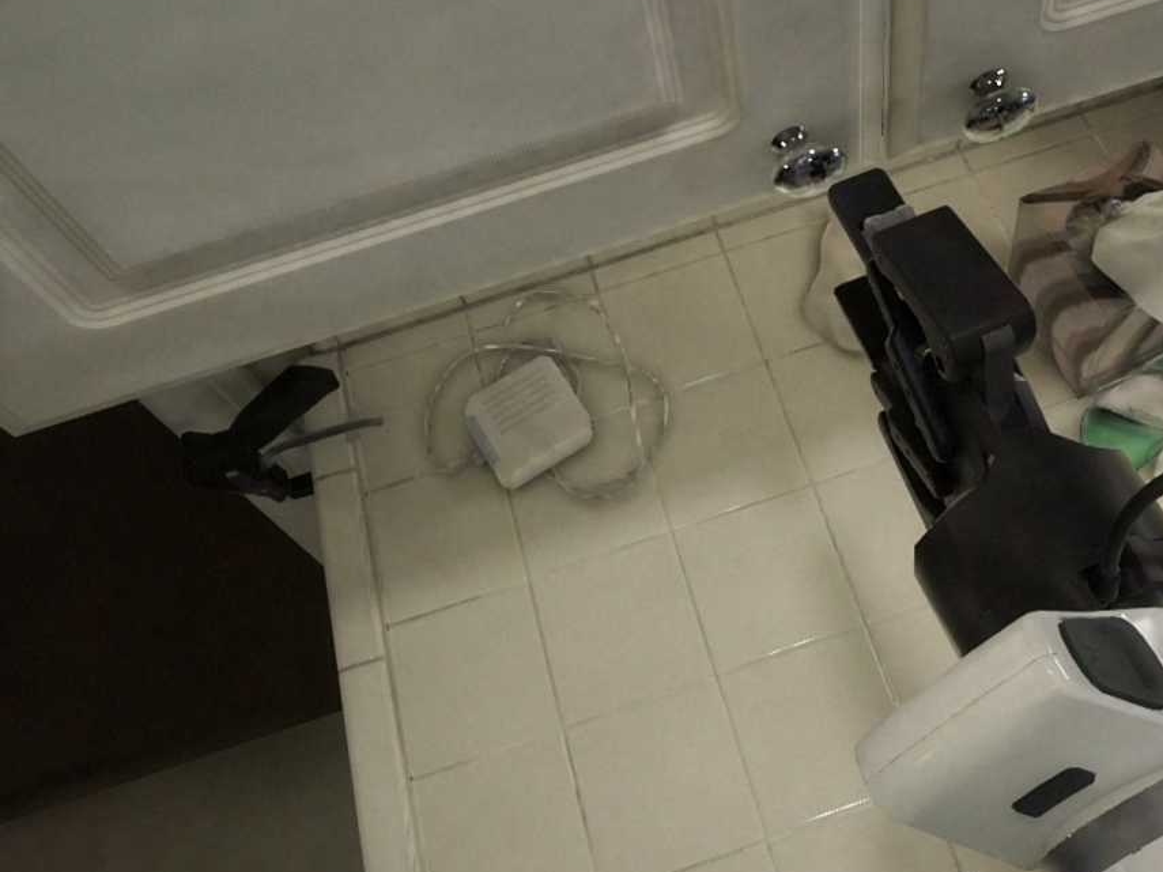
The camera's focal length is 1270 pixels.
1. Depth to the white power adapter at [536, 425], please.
968 millimeters
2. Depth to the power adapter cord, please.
915 millimeters
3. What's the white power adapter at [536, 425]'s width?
81 millimeters
